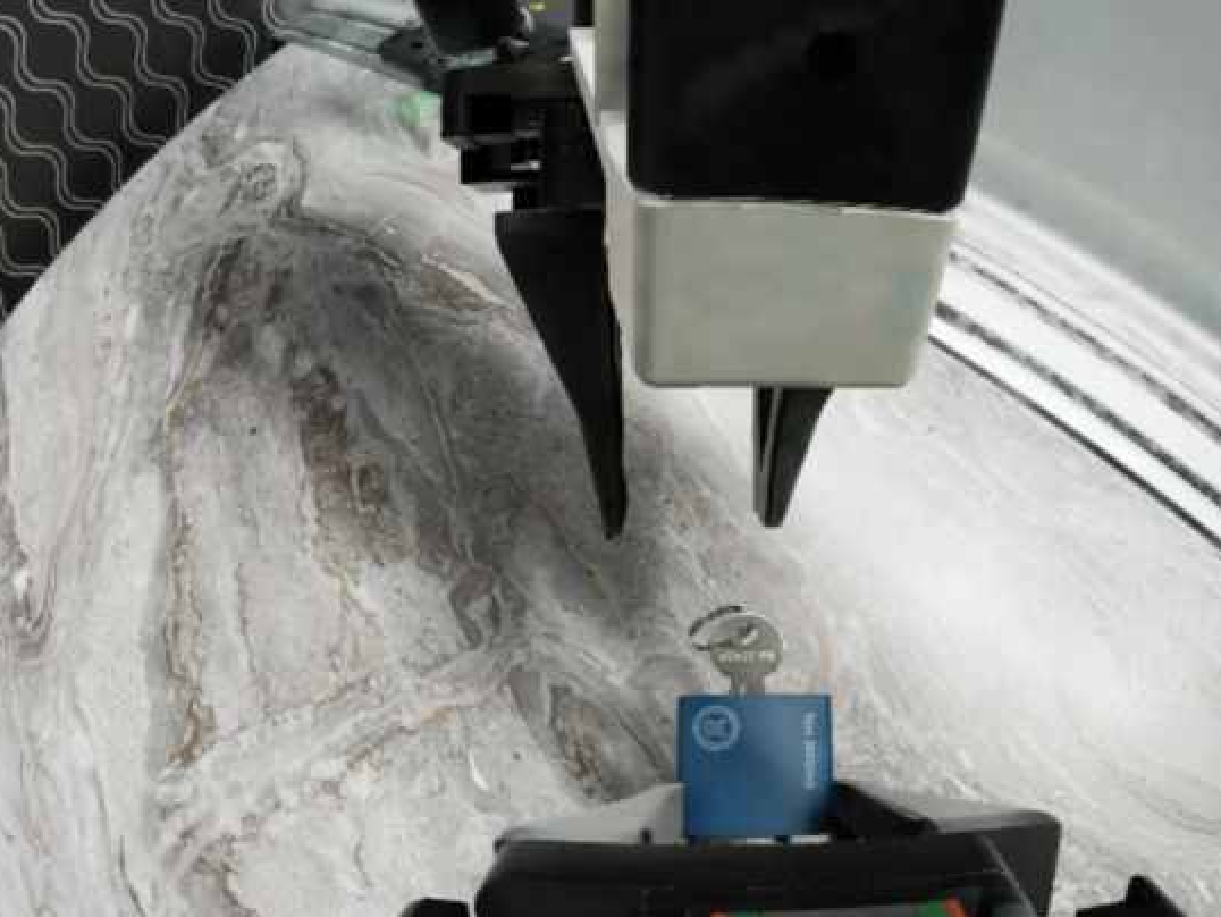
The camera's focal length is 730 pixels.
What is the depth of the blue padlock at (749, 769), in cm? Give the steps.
Physical size: about 3.7 cm
Edge pixels: (676, 769), (832, 769)
Size in the image = 832 - 676 = 156 px
Depth = focal length * physical size / size in the image = 730 * 3.7 / 156 = 17.3 cm
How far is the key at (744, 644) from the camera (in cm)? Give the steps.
Physical size: about 1.9 cm
Edge pixels: (717, 668), (773, 620)
Size in the image = sqrt((773 - 717)^2 + (668 - 620)^2) = 74 px
Depth = focal length * physical size / size in the image = 730 * 1.9 / 74 = 18.7 cm
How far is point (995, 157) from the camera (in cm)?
31.9
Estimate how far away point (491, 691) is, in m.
0.25
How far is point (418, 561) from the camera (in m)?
0.27
